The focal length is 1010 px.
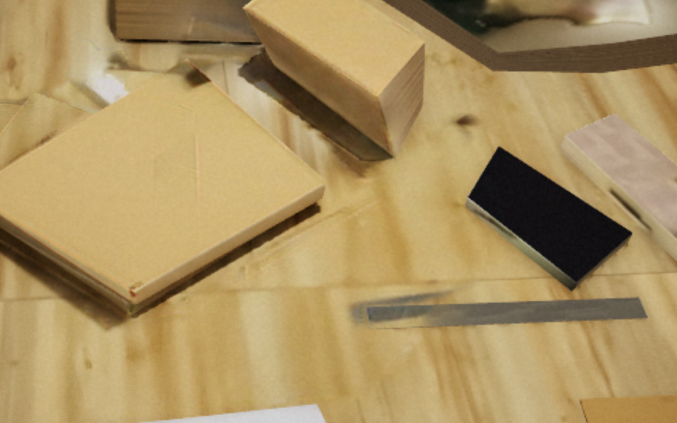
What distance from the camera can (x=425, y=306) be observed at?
93.0cm

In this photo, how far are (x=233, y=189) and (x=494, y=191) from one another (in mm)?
270

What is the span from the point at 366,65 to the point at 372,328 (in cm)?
27.0

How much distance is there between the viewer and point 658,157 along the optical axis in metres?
1.092

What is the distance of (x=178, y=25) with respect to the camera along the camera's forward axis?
112.4 centimetres

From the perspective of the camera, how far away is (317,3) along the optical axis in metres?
1.067

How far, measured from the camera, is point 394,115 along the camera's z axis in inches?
40.52

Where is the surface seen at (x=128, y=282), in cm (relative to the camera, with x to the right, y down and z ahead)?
(-17.7, 5.9, 85.1)

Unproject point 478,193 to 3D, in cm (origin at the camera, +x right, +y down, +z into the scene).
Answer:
(14.1, -1.8, 102.4)

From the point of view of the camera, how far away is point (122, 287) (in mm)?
850

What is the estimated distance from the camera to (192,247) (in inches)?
34.94

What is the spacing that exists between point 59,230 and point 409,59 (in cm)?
38.6

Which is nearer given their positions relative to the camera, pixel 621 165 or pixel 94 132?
pixel 94 132

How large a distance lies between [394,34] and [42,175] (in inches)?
15.06

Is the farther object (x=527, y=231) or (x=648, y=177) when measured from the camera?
(x=648, y=177)

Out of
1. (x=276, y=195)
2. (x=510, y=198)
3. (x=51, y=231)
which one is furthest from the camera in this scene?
(x=510, y=198)

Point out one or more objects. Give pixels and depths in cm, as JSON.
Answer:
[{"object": "grey ruler", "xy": [383, 318], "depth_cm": 91.3}, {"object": "pale pink block", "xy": [620, 172], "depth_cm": 106.5}, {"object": "black rectangular slab", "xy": [554, 210], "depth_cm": 102.3}]

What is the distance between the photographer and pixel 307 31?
40.59 inches
